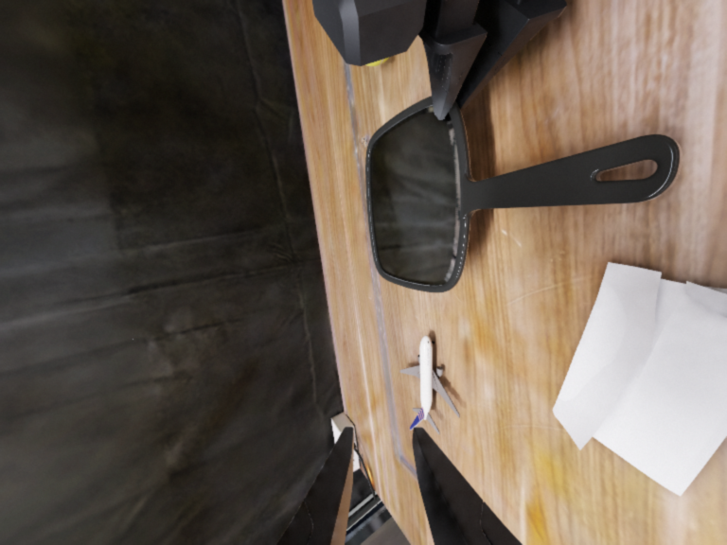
* **fingertips to the point at (548,47):** 0.291 m
* **fingertips to the point at (531,110):** 0.264 m
* **fingertips to the white paper near (655,408):** 0.199 m
* **fingertips to the black hand mirror near (409,232):** 0.204 m
* **fingertips to the point at (487,279):** 0.211 m
